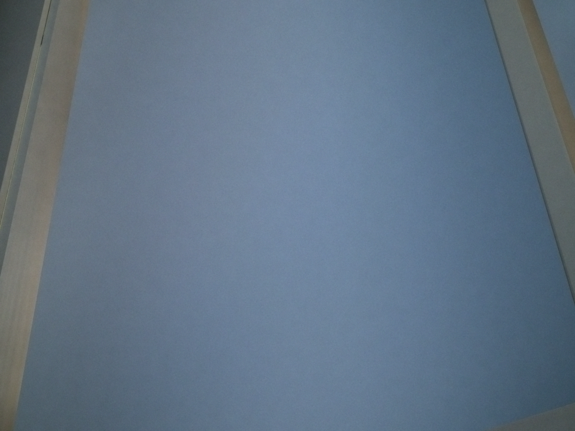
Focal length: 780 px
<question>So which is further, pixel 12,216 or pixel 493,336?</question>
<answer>pixel 12,216</answer>
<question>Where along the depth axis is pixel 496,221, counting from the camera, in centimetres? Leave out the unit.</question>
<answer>19.7</answer>
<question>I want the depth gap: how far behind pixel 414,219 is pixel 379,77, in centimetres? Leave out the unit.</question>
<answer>3.9</answer>
